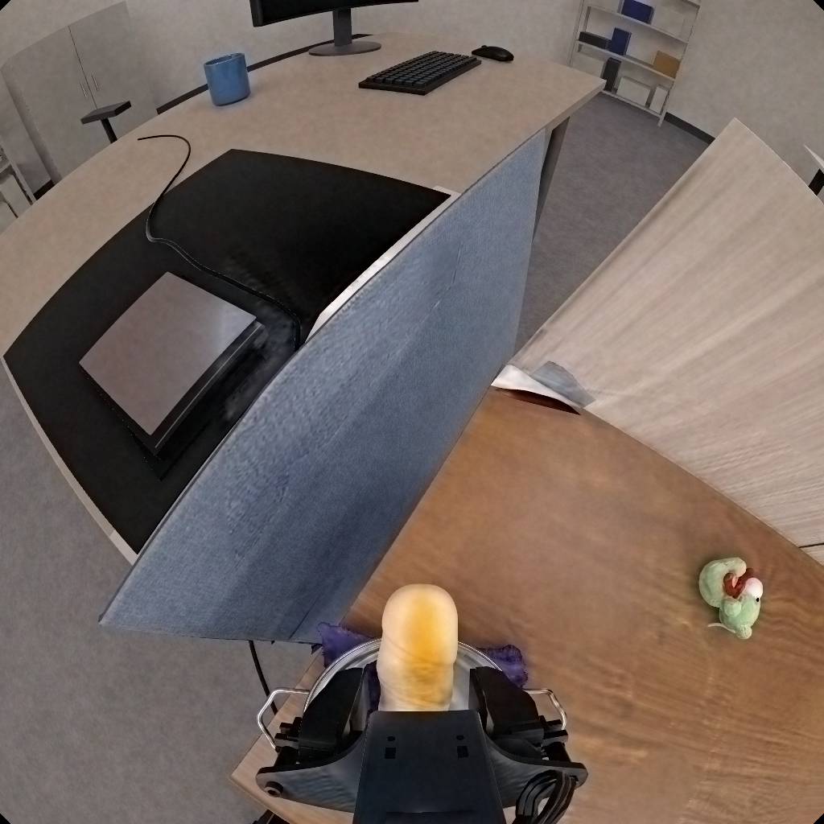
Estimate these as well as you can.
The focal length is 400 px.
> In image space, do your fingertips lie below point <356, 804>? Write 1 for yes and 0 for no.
0.
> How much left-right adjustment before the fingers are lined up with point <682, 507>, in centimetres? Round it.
19 centimetres to the right.
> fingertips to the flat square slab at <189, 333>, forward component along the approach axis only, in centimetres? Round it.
10 centimetres.
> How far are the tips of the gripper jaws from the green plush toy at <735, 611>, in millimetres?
205 millimetres.
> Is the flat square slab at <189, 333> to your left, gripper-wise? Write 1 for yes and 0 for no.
1
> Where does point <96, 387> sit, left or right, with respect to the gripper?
Left.
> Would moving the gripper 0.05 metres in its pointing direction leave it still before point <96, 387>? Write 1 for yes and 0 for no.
1
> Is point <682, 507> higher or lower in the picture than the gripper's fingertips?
Higher.
